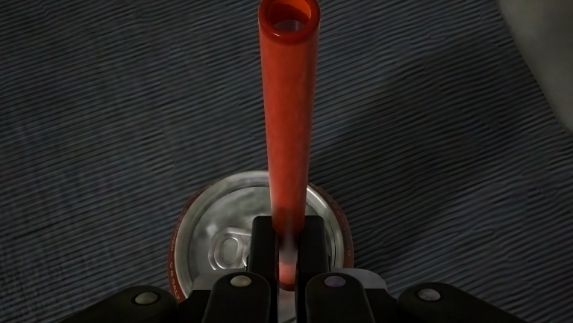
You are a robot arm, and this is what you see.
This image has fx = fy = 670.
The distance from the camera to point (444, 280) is 0.334 m.
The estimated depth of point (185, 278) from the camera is 0.214 m.
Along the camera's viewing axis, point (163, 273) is 0.335 m out.
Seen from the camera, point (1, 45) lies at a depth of 0.372 m.
